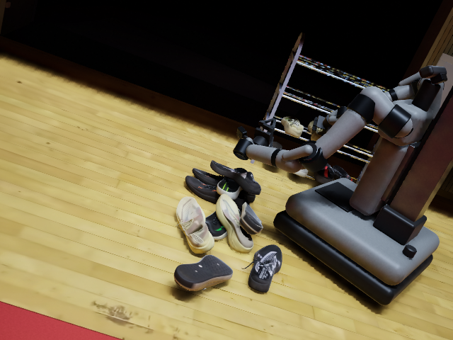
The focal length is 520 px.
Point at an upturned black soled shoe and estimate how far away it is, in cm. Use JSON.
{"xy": [188, 273], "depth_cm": 143.3}
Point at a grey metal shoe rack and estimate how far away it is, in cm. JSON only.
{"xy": [280, 90], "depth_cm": 234.3}
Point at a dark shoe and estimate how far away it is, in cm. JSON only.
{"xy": [208, 196], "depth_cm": 199.2}
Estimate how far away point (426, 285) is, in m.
2.032
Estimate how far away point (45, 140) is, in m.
1.971
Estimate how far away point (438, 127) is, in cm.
170.8
